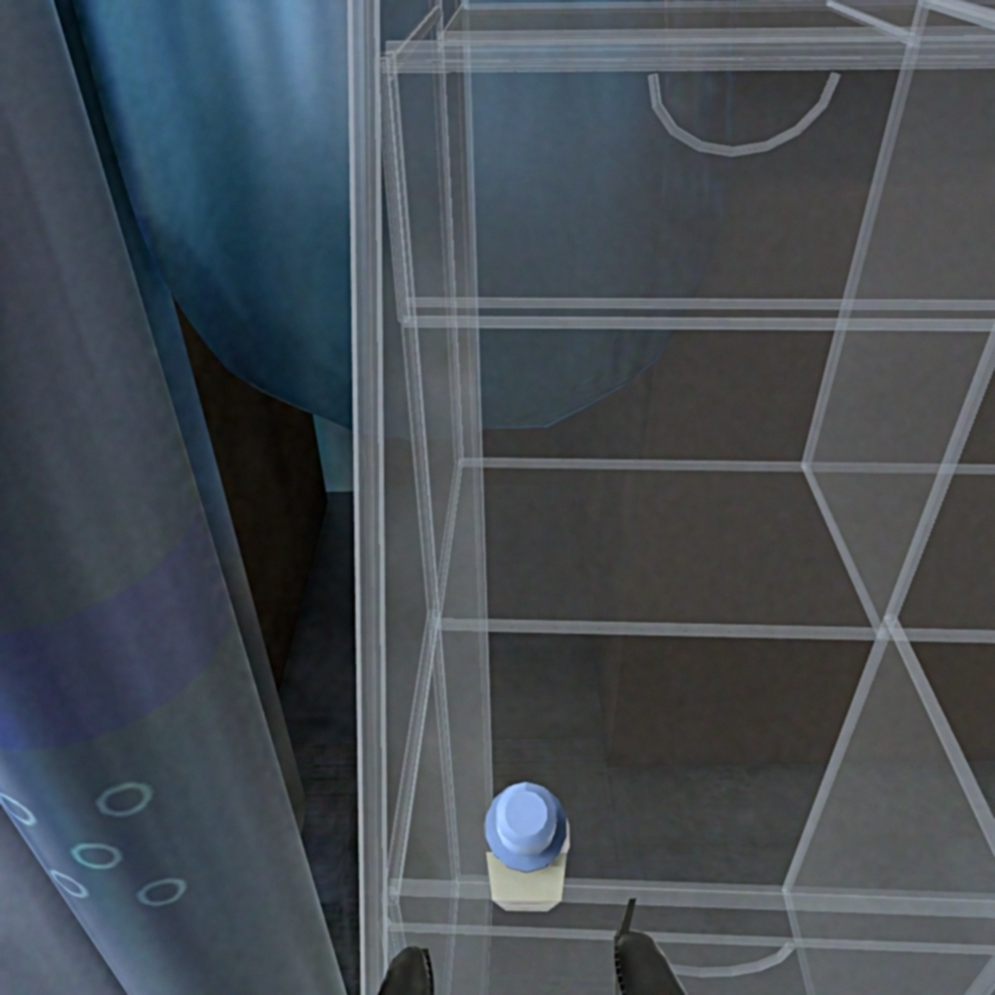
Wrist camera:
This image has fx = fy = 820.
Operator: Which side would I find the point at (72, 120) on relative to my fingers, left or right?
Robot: left
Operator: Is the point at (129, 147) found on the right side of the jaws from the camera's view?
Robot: no
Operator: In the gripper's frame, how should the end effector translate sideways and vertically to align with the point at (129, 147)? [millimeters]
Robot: left by 106, then up by 89
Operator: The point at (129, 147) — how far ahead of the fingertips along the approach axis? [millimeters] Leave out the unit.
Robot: 180
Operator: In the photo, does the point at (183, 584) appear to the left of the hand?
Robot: yes
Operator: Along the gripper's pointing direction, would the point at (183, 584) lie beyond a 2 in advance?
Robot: yes
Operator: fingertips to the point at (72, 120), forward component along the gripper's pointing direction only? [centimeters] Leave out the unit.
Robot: 8.1
